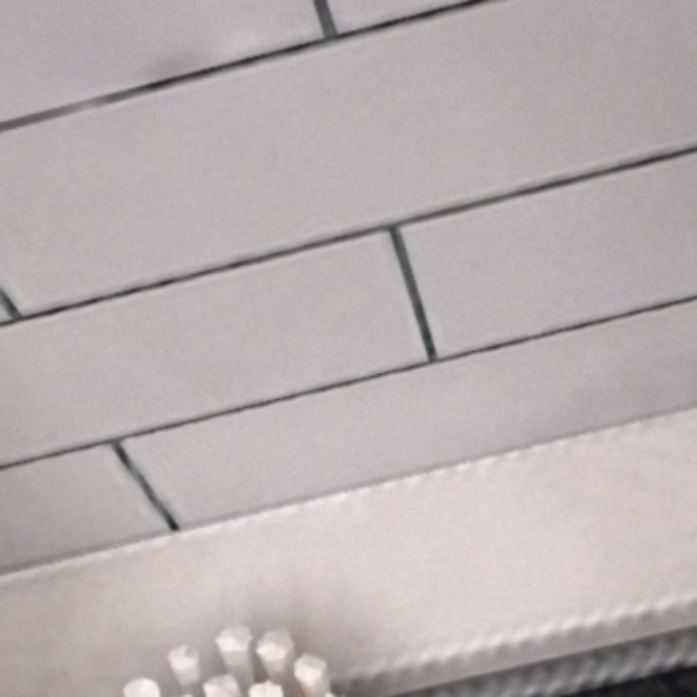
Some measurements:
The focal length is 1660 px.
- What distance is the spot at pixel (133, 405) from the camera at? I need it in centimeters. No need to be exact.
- 24 centimetres
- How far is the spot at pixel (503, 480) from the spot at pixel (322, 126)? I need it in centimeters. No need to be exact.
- 10 centimetres
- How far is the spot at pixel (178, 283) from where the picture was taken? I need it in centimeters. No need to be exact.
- 21 centimetres
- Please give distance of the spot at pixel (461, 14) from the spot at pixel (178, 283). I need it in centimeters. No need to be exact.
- 6 centimetres
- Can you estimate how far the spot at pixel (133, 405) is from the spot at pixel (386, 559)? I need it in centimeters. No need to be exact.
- 5 centimetres
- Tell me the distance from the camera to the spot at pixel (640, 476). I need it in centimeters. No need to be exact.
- 27 centimetres
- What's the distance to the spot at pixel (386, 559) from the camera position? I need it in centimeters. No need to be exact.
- 27 centimetres
